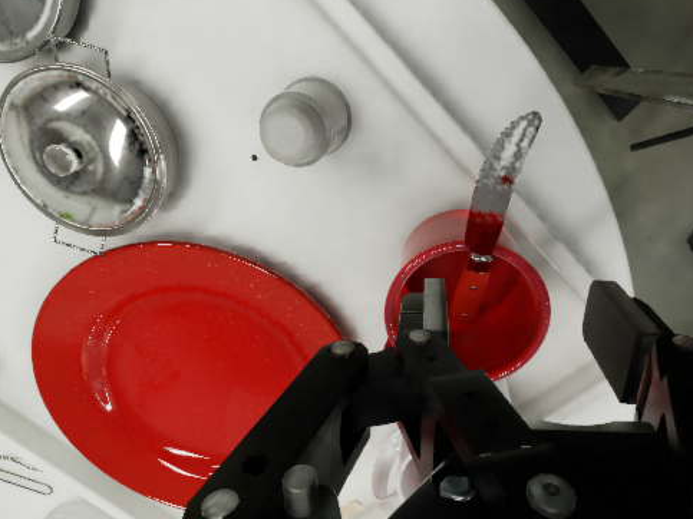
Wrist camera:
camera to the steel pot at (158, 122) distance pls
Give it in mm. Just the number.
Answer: 322
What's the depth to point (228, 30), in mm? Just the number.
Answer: 313
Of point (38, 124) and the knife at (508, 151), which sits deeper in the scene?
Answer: point (38, 124)
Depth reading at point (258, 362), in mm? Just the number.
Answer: 398
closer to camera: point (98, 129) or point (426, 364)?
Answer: point (426, 364)
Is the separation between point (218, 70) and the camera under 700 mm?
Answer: yes
